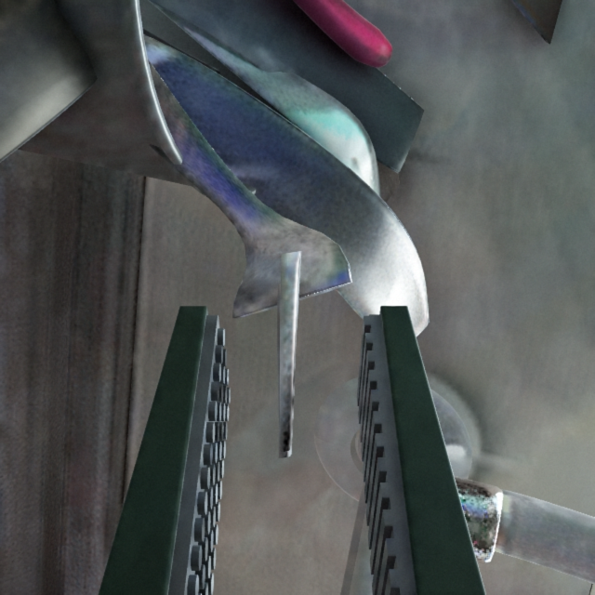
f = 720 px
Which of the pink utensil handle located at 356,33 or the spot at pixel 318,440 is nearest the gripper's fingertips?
the pink utensil handle located at 356,33
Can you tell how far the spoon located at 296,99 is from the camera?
0.187m
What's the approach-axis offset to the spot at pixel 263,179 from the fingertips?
0.061m
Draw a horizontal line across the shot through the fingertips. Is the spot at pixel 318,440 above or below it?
below
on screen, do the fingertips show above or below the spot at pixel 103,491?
above
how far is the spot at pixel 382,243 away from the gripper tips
0.066m
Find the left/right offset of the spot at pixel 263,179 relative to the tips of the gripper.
left 0.008m
